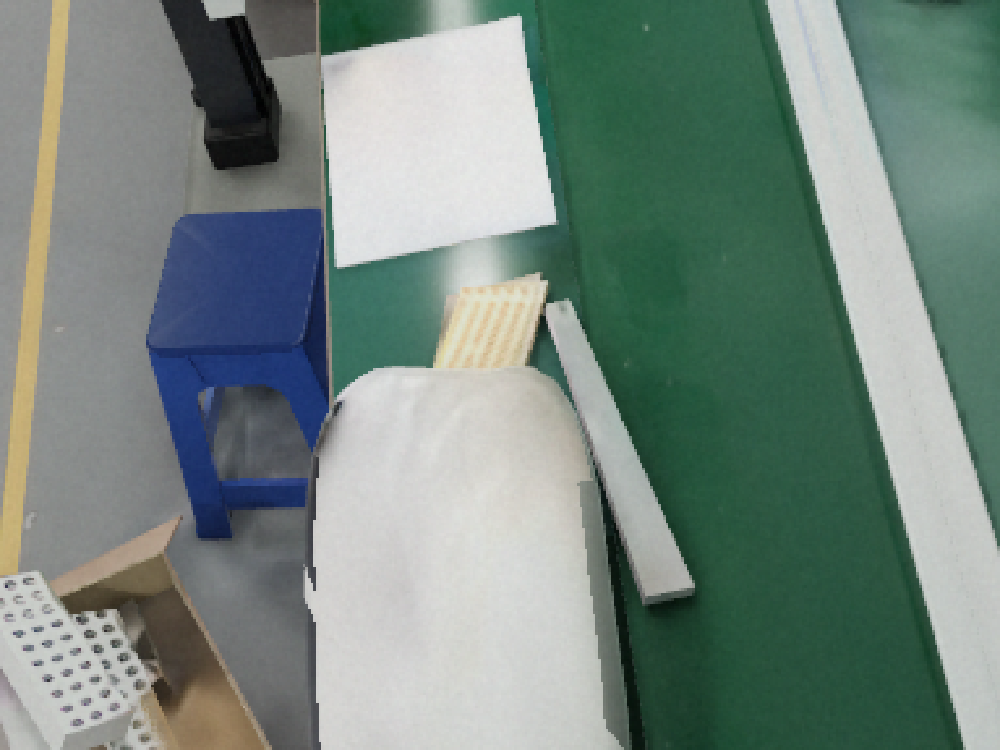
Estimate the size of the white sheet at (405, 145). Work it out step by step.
Real span: about 31.7 cm
Endpoints: (329, 161), (537, 120)
Span in the image = sqrt((537 - 329)^2 + (161 - 120)^2) = 212 px
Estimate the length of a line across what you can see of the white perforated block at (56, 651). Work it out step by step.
Real span: about 12.3 cm
Endpoints: (9, 681), (83, 635)
Span in the image = sqrt((83 - 9)^2 + (681 - 635)^2) = 87 px
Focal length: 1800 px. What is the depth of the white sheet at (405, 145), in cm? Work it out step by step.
Depth = focal length * real span / span in the image = 1800 * 31.7 / 212 = 269.2 cm
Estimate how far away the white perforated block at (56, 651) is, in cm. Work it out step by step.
Depth = focal length * real span / span in the image = 1800 * 12.3 / 87 = 254.5 cm
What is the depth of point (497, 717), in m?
1.976
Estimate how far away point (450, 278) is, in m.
2.523
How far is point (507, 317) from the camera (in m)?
2.436
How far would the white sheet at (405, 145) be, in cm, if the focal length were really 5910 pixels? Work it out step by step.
Depth = focal length * real span / span in the image = 5910 * 31.7 / 212 = 883.7 cm
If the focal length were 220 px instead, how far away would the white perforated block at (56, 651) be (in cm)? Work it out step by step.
Depth = focal length * real span / span in the image = 220 * 12.3 / 87 = 31.1 cm
